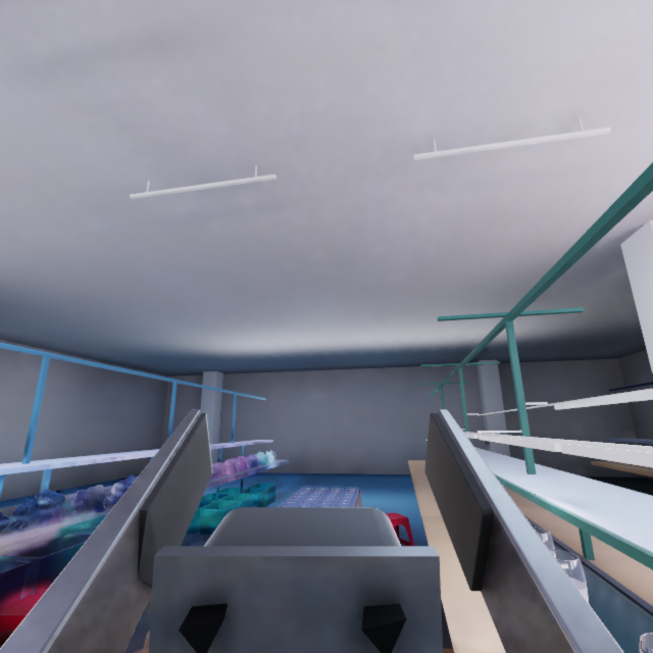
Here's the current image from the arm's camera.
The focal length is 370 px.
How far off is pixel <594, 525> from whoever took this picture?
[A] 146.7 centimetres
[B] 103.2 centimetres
B
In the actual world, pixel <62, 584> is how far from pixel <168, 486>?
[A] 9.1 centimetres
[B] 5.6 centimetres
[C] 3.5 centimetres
C
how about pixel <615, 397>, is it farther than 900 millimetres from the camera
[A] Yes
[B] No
A
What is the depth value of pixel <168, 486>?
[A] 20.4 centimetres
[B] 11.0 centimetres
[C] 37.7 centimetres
B
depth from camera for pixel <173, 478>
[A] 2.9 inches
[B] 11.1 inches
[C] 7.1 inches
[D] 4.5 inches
D
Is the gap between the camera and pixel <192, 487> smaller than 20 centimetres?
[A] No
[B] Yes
B
